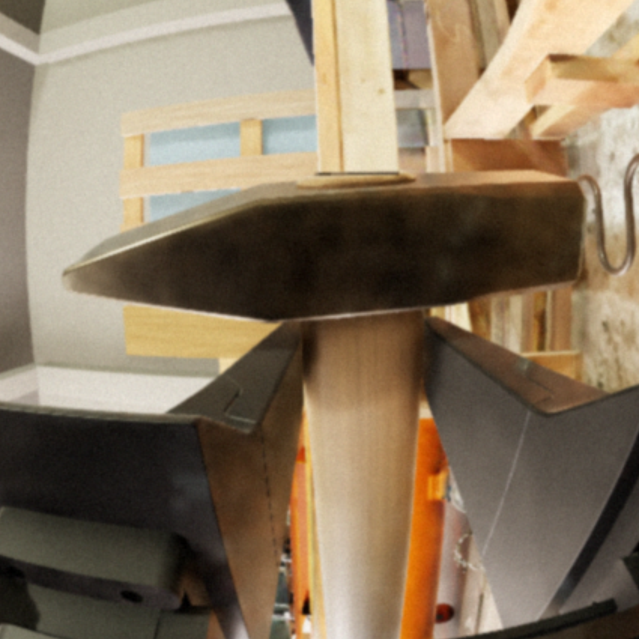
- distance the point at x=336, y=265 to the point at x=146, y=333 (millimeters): 1687
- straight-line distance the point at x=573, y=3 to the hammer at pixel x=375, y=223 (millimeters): 277
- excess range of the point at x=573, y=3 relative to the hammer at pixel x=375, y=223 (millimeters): 140
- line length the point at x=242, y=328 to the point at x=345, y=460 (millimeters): 1510
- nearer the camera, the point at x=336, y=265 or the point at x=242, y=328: point at x=336, y=265
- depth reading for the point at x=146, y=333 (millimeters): 1644
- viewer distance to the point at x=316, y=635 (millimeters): 1370
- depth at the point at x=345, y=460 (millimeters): 107
